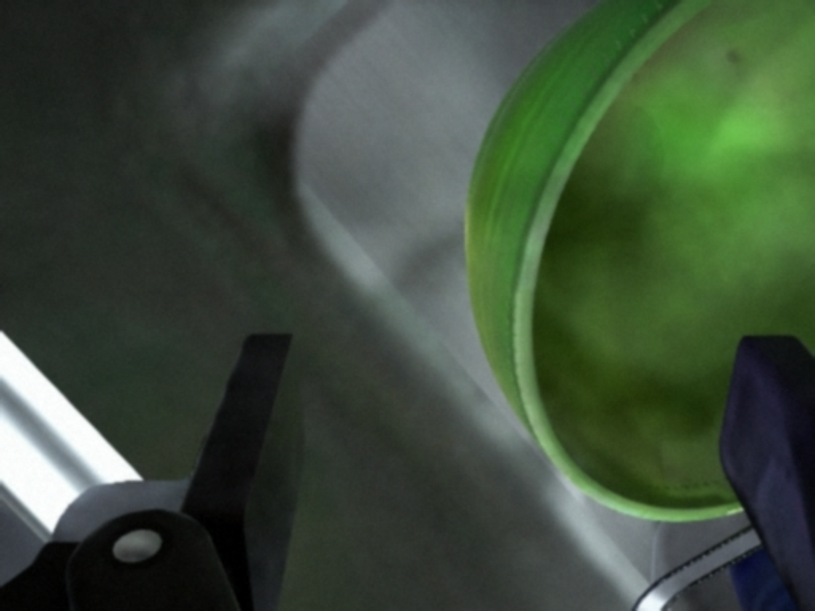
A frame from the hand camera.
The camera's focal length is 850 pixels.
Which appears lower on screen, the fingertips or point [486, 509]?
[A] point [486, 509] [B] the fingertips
A

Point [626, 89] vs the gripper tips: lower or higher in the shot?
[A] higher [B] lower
A

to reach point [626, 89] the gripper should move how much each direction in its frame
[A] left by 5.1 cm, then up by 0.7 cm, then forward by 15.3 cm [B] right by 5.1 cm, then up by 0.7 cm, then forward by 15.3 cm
B

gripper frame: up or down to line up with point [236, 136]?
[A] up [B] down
B

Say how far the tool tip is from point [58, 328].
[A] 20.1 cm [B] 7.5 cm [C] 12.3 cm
C

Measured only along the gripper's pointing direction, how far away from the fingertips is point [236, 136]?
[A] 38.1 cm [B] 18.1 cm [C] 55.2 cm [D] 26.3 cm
B

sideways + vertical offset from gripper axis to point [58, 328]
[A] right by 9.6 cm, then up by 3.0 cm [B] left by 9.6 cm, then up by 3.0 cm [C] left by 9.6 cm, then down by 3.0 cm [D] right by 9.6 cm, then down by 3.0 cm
C

